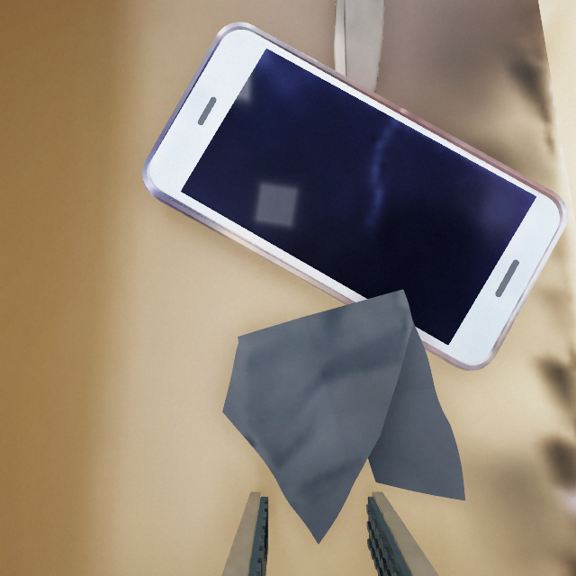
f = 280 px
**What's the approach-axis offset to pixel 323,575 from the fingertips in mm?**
9 millimeters.

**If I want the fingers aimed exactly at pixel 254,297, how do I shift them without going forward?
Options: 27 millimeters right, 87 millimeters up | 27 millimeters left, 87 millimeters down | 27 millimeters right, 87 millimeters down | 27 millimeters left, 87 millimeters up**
27 millimeters left, 87 millimeters up

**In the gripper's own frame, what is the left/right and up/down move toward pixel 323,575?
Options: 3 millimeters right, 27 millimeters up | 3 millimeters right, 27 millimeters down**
3 millimeters right, 27 millimeters down

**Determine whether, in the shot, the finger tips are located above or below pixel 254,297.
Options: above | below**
below

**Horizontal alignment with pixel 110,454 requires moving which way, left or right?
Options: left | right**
left

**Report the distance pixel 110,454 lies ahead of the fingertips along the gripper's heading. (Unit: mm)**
10 millimeters.

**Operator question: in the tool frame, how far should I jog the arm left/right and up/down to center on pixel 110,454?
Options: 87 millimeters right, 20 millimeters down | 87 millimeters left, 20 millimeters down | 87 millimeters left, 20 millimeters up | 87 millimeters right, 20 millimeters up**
87 millimeters left, 20 millimeters up

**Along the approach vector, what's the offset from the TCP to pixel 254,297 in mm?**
10 millimeters.

